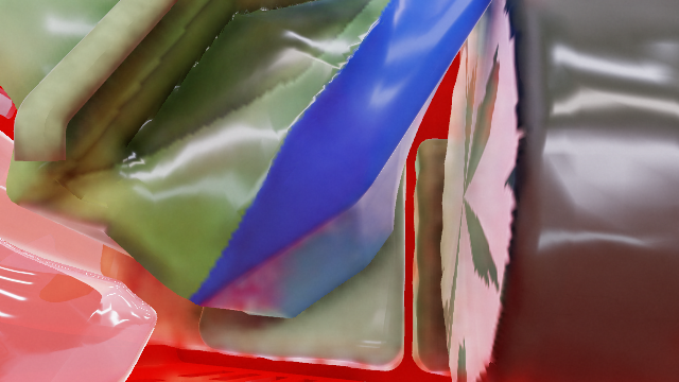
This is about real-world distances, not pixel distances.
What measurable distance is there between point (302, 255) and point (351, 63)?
0.037m

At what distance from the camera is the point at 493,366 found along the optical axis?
65mm

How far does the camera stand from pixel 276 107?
60 mm

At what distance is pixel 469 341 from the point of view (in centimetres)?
8.2

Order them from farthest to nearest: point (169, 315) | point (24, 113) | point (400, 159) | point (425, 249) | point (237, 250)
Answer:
point (425, 249) → point (169, 315) → point (400, 159) → point (237, 250) → point (24, 113)

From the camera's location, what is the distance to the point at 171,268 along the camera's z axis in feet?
0.198

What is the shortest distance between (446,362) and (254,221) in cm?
9.9

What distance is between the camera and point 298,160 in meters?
0.063

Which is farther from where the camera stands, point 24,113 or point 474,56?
point 474,56

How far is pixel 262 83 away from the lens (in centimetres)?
6.0

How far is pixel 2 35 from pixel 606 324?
0.285 ft

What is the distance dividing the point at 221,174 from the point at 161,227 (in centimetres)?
1.2

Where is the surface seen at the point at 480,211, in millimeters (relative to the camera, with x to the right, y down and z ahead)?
(29, 4, 79)

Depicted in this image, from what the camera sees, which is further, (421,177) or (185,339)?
(421,177)

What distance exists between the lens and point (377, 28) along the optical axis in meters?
0.064

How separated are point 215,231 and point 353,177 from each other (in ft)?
0.079

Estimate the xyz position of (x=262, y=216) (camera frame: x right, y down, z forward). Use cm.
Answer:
(-1.2, 0.4, 6.2)

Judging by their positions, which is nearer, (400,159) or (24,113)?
(24,113)

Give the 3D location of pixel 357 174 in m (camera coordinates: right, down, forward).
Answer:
(0.003, -0.003, 0.067)

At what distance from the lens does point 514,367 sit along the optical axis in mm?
62

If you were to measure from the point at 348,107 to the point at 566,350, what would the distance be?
0.050 meters

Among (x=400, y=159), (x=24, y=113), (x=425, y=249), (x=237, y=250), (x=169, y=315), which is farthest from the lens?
(x=425, y=249)

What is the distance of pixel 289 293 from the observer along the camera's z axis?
0.090m
